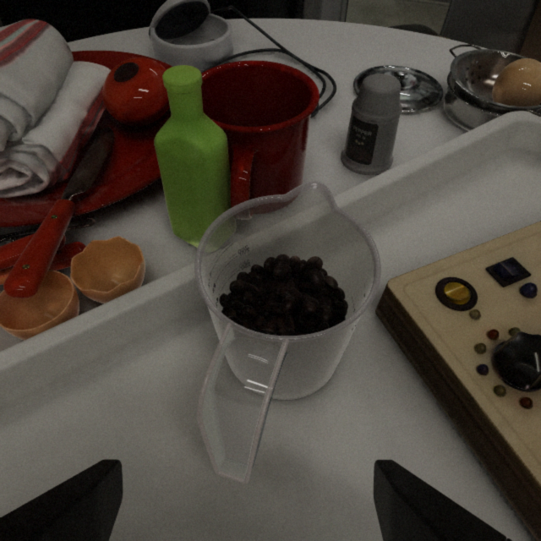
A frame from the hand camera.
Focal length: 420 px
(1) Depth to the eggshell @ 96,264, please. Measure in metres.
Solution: 0.28
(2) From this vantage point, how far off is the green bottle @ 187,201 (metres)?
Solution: 0.27
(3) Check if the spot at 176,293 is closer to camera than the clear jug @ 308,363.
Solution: No
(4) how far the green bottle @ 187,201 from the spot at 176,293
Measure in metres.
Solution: 0.06
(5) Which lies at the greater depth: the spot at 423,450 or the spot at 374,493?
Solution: spot at 423,450
